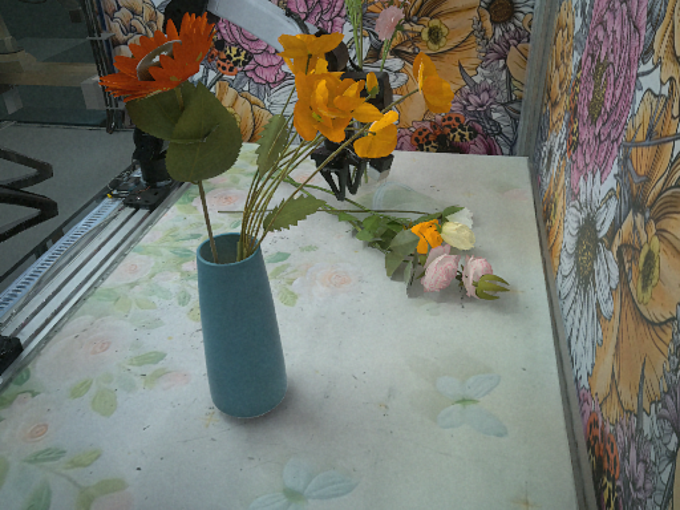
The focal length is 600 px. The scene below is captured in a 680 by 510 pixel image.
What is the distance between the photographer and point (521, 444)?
2.232 ft

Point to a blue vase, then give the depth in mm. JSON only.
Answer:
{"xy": [235, 387], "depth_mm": 689}

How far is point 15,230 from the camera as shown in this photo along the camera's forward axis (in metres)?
0.542

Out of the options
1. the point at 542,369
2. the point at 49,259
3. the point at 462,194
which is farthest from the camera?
the point at 462,194

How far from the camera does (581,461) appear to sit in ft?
2.257

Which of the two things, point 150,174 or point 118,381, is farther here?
point 150,174

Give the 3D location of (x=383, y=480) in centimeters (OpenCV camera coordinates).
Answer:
(4.7, 24.3, 64.5)

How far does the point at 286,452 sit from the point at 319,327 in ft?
0.728

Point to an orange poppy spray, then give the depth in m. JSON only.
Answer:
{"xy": [304, 56], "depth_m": 0.602}

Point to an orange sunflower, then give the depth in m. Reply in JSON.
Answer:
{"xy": [145, 83], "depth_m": 0.441}

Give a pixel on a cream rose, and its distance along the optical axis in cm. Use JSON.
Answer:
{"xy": [458, 233], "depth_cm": 98.0}

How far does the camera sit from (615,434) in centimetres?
59.6

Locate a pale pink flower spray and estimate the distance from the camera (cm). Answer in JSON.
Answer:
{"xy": [446, 268], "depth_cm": 88.6}

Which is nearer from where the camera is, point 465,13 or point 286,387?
point 286,387

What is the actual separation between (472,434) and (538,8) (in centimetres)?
92.7

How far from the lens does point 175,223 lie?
1.133 m

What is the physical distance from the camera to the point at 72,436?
70.8 centimetres

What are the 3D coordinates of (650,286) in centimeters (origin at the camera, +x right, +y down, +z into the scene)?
(27.5, 2.8, 53.0)

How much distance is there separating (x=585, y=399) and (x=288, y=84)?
1.001 metres

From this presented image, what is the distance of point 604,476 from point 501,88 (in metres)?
0.940

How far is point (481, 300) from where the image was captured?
90.7 centimetres

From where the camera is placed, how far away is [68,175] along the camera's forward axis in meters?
1.332
